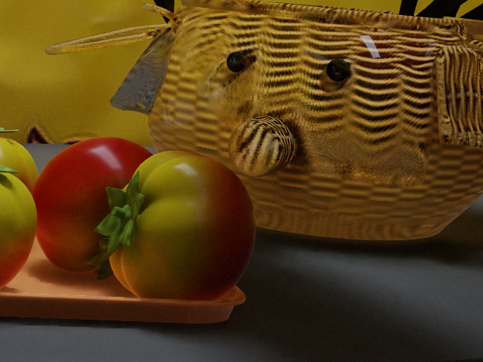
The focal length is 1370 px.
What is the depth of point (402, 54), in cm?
80.2
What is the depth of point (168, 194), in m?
0.598
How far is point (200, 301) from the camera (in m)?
0.601
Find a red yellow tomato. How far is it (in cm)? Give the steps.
Position in the image: (162, 210)
Endpoints: (101, 222), (255, 228)
Apparent span = sqrt((255 - 101)**2 + (228 - 222)**2) = 154 px
True span ~ 7.1 cm
Distance from the camera = focal length * true span / apparent span = 1370 * 7.1 / 154 = 63.2 cm
